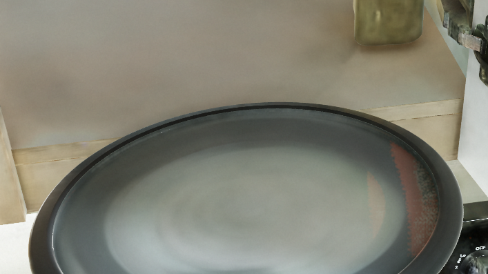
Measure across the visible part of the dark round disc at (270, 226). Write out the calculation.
True size: about 28.5 cm
Opposite edges: (29, 260), (462, 199)
Size in the image = sqrt((462 - 29)^2 + (260 - 199)^2) = 437 px
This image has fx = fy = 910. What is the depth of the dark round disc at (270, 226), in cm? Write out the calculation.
Depth = focal length * true size / size in the image = 910 * 28.5 / 437 = 59.3 cm
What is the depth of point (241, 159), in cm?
69.4
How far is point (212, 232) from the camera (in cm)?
61.4
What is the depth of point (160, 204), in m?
0.646
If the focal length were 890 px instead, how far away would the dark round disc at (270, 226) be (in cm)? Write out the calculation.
Depth = focal length * true size / size in the image = 890 * 28.5 / 437 = 58.0 cm
